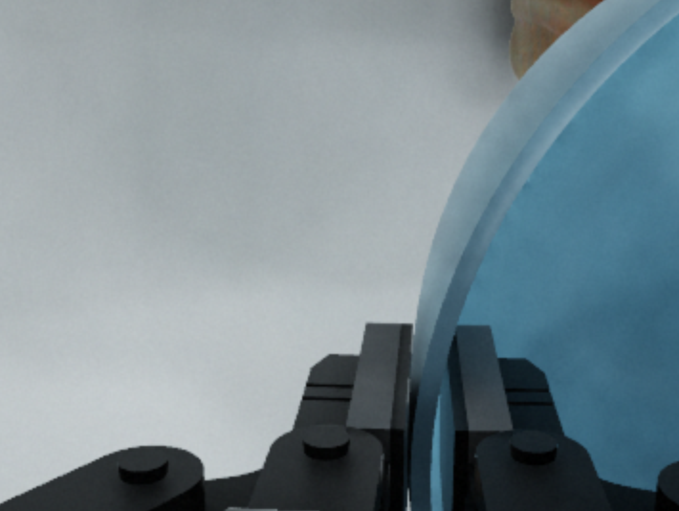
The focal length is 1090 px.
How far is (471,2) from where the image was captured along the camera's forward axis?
27.3cm

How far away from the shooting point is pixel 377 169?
28.3cm

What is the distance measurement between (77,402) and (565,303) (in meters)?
0.14

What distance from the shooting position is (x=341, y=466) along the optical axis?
0.11m

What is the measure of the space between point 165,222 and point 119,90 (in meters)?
0.04

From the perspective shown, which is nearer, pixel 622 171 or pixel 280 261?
pixel 622 171

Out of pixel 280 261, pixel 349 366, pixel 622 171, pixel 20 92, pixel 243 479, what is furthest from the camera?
pixel 280 261

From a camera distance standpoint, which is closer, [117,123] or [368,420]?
[368,420]

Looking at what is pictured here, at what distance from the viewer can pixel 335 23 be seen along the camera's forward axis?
0.886ft

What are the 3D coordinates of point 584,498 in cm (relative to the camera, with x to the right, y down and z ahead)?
(2.4, 2.4, 10.6)

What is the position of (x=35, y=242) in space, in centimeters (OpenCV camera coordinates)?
(-7.6, -0.3, 27.7)

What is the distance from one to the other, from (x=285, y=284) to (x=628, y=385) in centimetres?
10.3

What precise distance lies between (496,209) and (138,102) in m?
0.16

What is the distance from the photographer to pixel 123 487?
0.357 feet

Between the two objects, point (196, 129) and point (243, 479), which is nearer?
point (243, 479)

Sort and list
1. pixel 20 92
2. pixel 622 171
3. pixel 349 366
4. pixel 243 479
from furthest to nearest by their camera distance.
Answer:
pixel 20 92 → pixel 622 171 → pixel 349 366 → pixel 243 479

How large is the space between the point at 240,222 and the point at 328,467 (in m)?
0.17

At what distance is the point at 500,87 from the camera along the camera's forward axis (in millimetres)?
281

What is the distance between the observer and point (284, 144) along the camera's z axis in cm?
27.8

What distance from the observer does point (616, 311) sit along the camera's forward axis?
214 millimetres

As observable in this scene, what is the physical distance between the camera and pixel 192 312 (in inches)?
11.35

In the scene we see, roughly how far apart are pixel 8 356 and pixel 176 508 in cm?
19.1

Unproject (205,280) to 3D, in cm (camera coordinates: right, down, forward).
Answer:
(-3.5, 0.6, 28.6)
